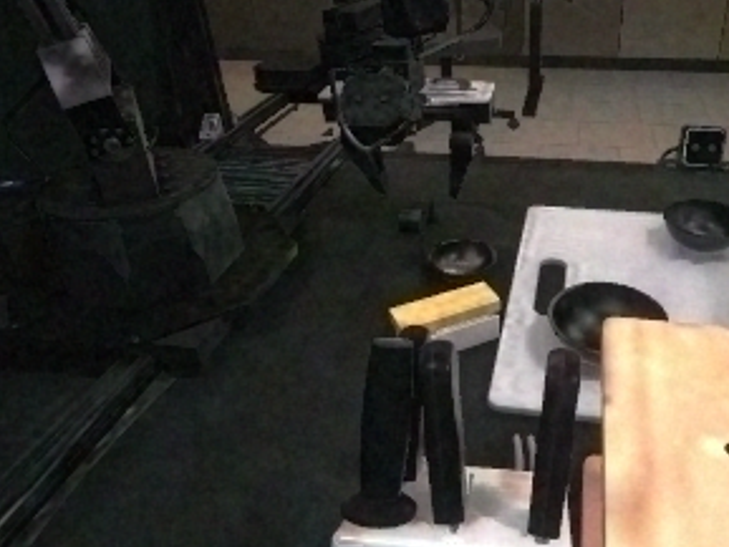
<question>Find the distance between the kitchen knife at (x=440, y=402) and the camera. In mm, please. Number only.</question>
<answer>186</answer>
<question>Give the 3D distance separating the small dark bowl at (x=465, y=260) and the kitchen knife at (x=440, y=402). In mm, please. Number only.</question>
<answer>358</answer>
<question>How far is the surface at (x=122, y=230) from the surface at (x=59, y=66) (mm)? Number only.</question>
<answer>109</answer>
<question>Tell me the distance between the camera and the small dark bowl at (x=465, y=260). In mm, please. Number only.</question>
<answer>534</answer>
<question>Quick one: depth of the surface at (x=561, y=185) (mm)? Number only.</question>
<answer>642</answer>
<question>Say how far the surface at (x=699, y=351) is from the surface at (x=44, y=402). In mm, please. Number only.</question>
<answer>419</answer>
